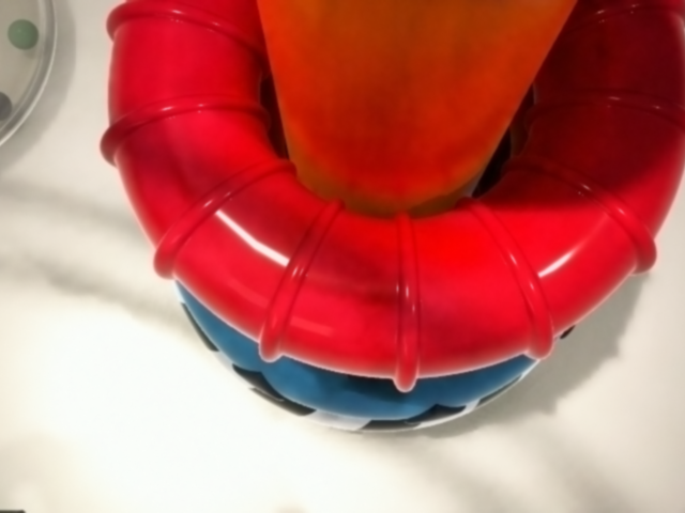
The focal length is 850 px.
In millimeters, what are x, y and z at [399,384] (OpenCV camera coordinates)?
(8, 19, 125)

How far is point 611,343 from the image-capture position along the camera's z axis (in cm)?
21.9

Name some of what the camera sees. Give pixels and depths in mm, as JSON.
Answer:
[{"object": "ribbed ring", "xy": [229, 177], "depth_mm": 123}]

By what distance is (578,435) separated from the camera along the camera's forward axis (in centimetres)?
21.4

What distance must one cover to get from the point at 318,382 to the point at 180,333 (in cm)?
6.4

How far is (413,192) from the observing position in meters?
0.13

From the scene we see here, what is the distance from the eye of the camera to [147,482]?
0.691ft

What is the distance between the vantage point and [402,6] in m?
0.07

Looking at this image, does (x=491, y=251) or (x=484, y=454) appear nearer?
(x=491, y=251)

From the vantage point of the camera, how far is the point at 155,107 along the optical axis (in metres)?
0.12

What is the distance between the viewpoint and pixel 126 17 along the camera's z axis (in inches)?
5.14

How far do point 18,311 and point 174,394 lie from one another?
47 millimetres

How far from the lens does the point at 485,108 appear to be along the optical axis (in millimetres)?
102

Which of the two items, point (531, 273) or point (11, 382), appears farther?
point (11, 382)

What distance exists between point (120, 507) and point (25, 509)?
2.4cm

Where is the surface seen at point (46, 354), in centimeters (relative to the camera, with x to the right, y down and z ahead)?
(-7.6, 2.5, 21.8)

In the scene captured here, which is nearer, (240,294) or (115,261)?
(240,294)

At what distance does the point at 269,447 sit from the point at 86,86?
111 millimetres
